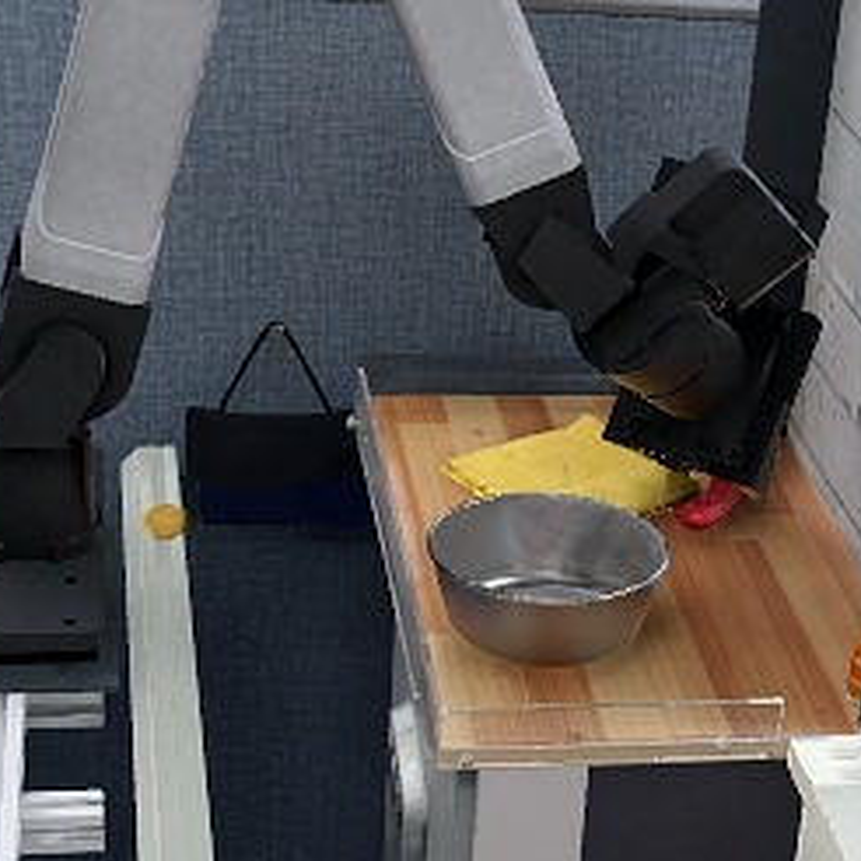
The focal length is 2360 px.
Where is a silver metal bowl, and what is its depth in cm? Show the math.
Location: (582, 589)
Opposite edges: (437, 581), (658, 581)
Size in the image = 658 - 437 = 221 px
Actual size ≈ 10.7 cm
Depth = focal length * actual size / size in the image = 2360 * 10.7 / 221 = 114.3 cm
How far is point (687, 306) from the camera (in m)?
1.148
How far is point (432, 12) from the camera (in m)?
1.054
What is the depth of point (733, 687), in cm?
115.8
